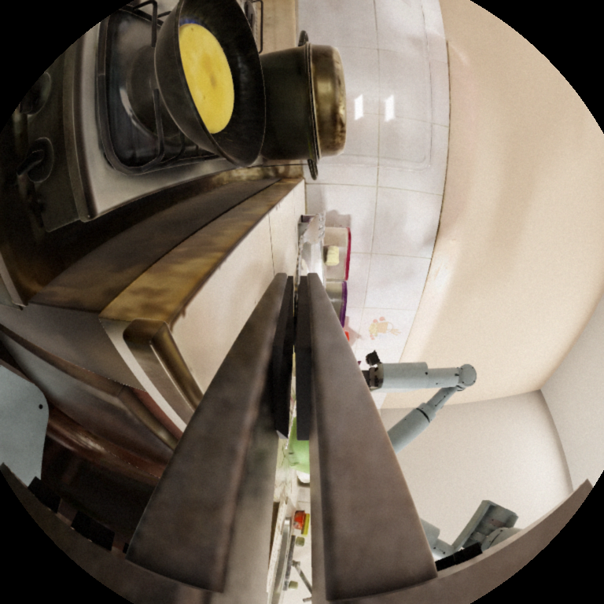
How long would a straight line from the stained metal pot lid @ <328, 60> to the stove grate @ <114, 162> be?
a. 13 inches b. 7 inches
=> a
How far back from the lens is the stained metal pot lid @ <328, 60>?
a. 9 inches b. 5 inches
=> a
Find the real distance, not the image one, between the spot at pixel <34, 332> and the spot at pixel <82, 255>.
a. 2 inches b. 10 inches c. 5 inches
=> c
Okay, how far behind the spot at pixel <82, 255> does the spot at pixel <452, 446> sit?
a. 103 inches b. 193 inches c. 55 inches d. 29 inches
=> d
